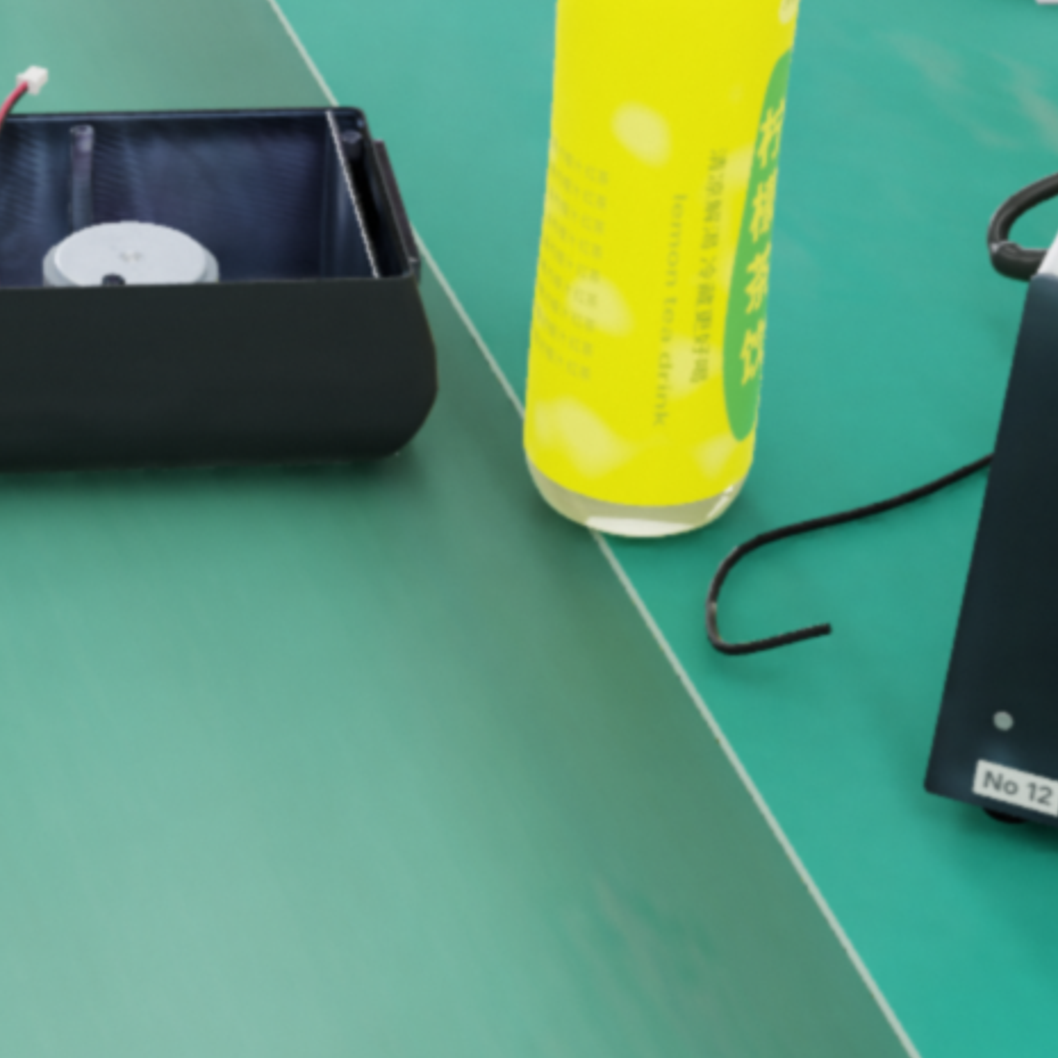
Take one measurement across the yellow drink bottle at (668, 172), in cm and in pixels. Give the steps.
Real span ~ 5.7 cm
Opposite edges: (548, 163), (775, 180)
Span in pixels = sqrt((775 - 548)**2 + (180 - 163)**2) = 228 px
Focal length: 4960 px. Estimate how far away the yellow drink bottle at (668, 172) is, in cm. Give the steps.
Distance from the camera = focal length * real span / span in pixels = 4960 * 5.7 / 228 = 124.0 cm
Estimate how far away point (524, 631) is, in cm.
125.8
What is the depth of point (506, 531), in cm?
129.9
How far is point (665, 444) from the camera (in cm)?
127.1
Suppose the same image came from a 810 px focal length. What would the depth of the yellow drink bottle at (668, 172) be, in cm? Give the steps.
Distance from the camera = focal length * real span / span in pixels = 810 * 5.7 / 228 = 20.2 cm
